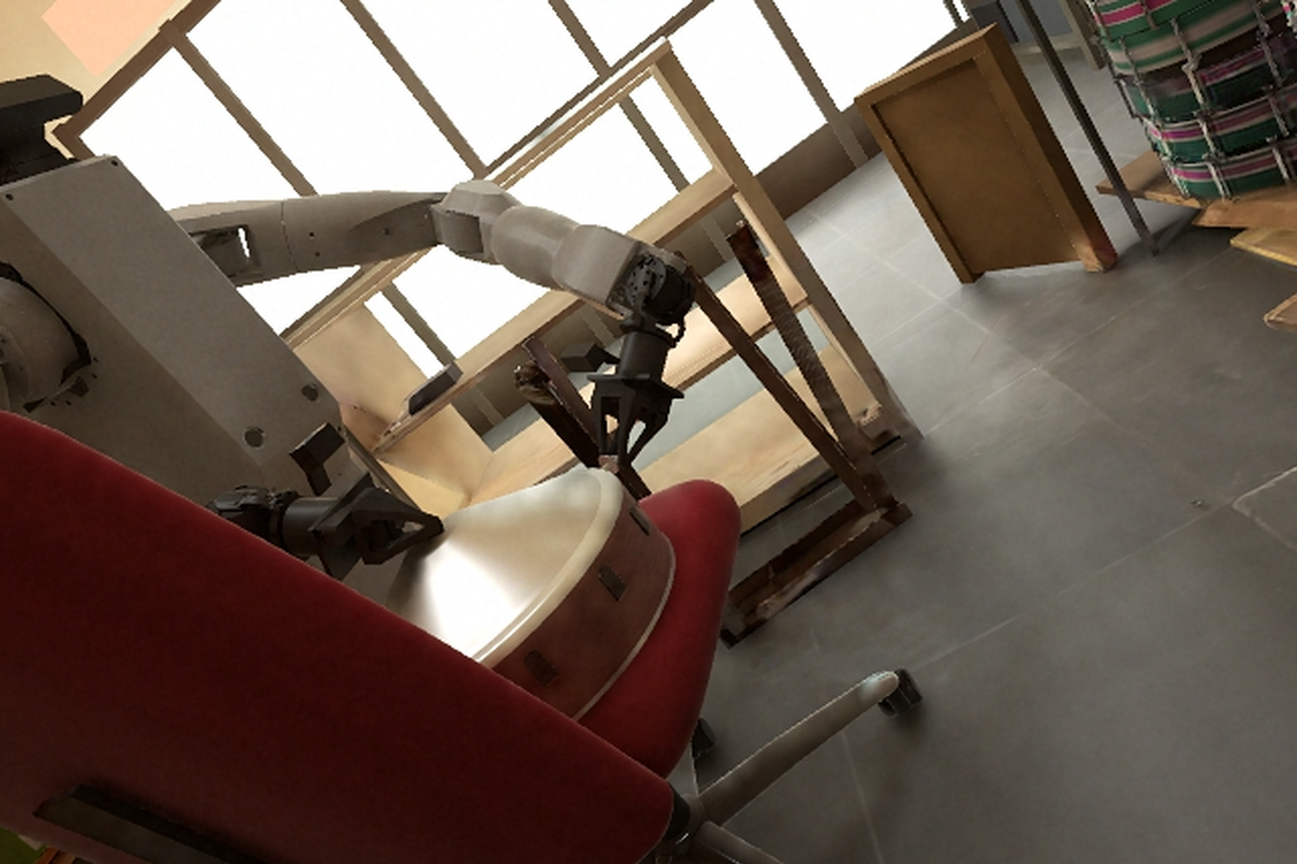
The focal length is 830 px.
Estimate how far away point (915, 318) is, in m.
2.082
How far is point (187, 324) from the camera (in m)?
1.048
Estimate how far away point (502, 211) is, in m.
1.197
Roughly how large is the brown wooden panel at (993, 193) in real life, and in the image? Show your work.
Real size ≈ 51.4 cm
Endpoints: (924, 59), (1031, 266)
Size in pixels = √((1031 - 924)² + (266 - 59)²) = 233 px
